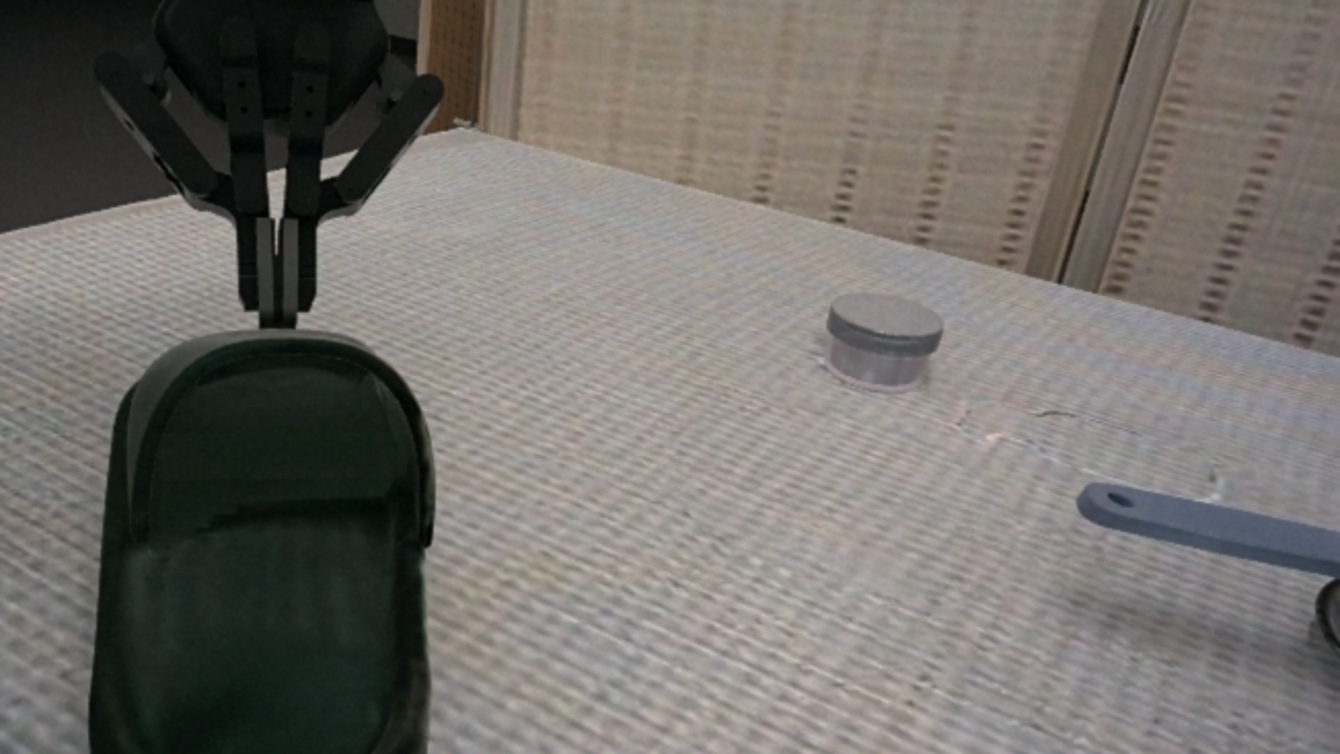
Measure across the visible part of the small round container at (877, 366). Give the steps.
Actual span ≈ 5.3 cm
Endpoints: (824, 355), (922, 377)
Apparent span = √((922 − 824)² + (377 − 355)²) = 100 px
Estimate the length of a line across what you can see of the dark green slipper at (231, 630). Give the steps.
Actual span ≈ 9.1 cm
Endpoints: (96, 629), (427, 633)
Apparent span = √((427 − 96)² + (633 − 629)²) = 331 px
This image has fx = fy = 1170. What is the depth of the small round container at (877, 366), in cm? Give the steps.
Distance = focal length × actual span / apparent span = 1170 × 5.3 / 100 = 62.0 cm
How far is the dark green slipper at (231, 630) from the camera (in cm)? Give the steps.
Distance = focal length × actual span / apparent span = 1170 × 9.1 / 331 = 32.2 cm
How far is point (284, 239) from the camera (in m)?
0.420
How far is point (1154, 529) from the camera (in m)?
0.418
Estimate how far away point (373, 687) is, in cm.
32.6
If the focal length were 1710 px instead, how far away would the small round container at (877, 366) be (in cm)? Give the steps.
Distance = focal length × actual span / apparent span = 1710 × 5.3 / 100 = 90.6 cm
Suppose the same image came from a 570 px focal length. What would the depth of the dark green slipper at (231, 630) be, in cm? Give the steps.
Distance = focal length × actual span / apparent span = 570 × 9.1 / 331 = 15.7 cm
